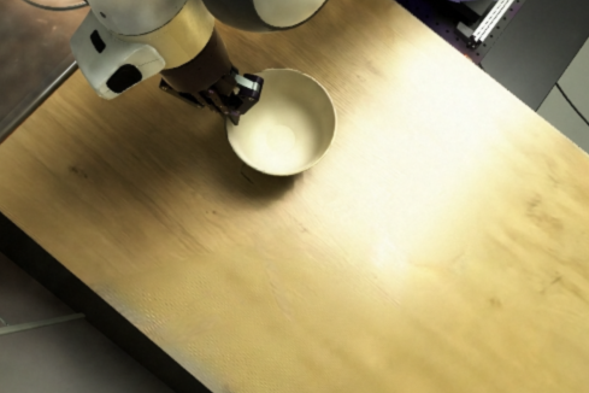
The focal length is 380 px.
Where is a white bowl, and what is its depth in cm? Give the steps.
Location: (306, 119)
Opposite edges: (251, 168), (314, 79)
Size in pixels = sqrt((314 - 251)^2 + (168 - 79)^2) = 109 px
True size: about 15.0 cm
Distance = focal length * true size / size in pixels = 380 * 15.0 / 109 = 52.3 cm
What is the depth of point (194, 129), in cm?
57.3
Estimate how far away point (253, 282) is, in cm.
54.9
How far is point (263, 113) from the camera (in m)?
0.564
